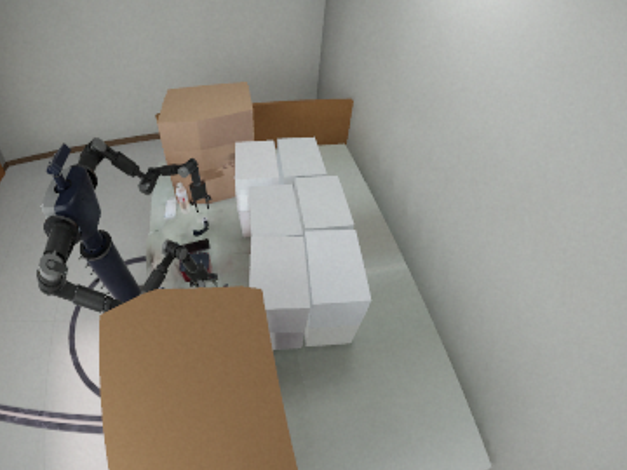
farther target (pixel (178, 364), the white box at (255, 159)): The white box at (255, 159).
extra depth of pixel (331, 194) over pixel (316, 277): 31 centimeters.
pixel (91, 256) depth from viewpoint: 135 centimeters.
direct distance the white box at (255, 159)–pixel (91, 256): 99 centimeters.
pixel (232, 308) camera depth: 95 centimeters.
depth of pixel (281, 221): 147 centimeters.
